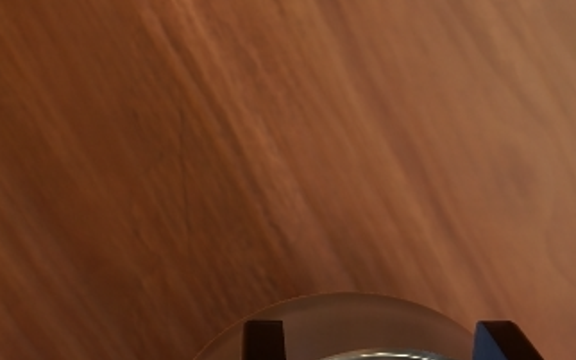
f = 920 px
Q1. Find the distance between the spot at pixel (167, 332) and the camera. Round it.
A1. about 11 inches

Q2. Let me know the depth of the spot at pixel (492, 101). Round it.
A2. about 10 inches

Q3. Distance from the spot at pixel (433, 228) to the spot at pixel (88, 151)? Round it.
A3. about 4 inches

Q4. In this picture, how far from the camera is the spot at pixel (433, 228)? Round it.
A4. about 11 inches

Q5. Not the pixel distance, the real one: how far is the spot at pixel (117, 221) from the spot at pixel (294, 280)? Round it.
A5. about 2 inches

